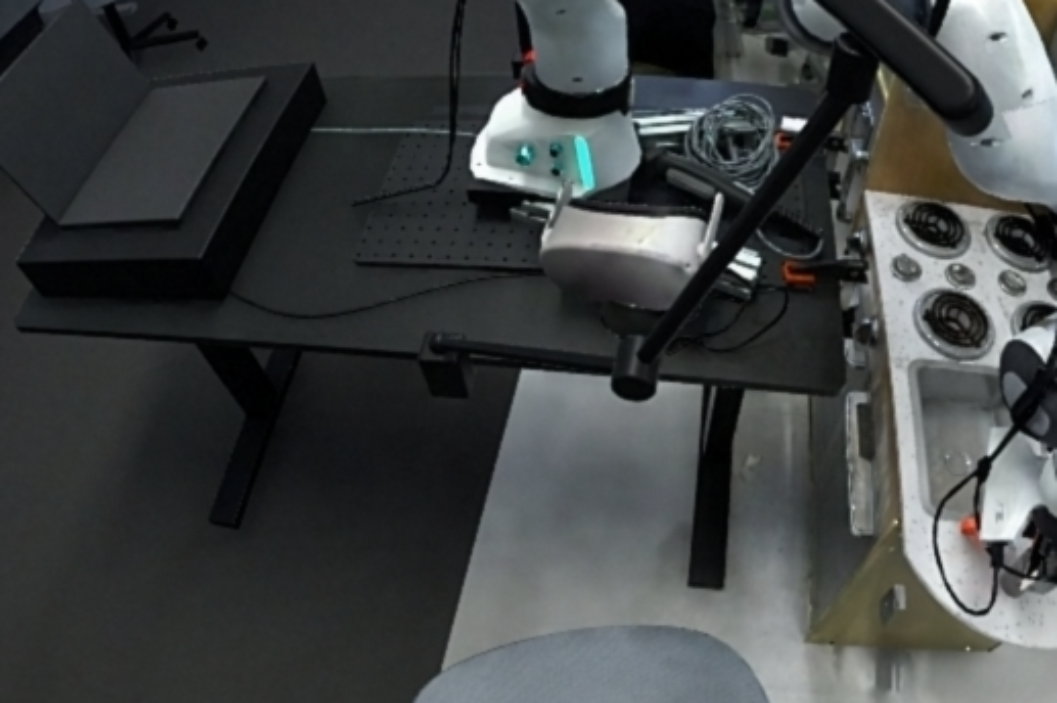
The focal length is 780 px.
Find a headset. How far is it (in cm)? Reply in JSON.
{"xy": [577, 242], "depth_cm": 80.0}
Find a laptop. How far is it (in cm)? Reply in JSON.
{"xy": [58, 146], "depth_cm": 97.5}
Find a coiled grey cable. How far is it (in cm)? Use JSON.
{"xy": [739, 109], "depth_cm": 102.7}
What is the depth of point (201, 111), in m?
1.09
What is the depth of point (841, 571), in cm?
119.2
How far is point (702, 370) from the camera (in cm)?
87.8
